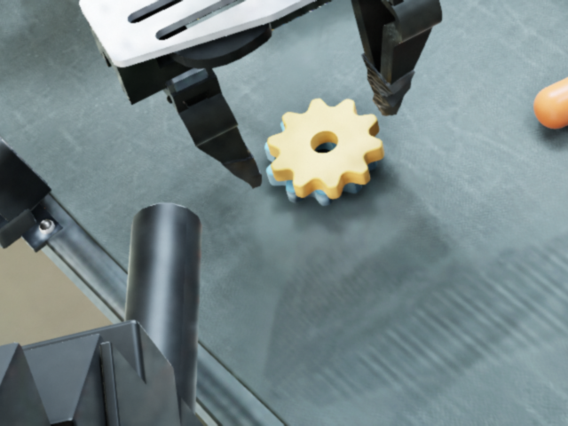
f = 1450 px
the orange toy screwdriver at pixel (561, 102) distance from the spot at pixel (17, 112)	274 mm
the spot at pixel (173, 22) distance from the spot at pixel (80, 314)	752 mm
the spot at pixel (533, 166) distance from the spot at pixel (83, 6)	220 mm
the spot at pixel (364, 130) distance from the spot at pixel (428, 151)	33 mm
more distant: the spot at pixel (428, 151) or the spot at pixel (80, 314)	the spot at pixel (80, 314)
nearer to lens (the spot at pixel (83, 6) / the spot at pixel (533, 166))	the spot at pixel (83, 6)
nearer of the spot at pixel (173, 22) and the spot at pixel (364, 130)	the spot at pixel (173, 22)
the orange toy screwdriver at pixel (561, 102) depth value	652 mm
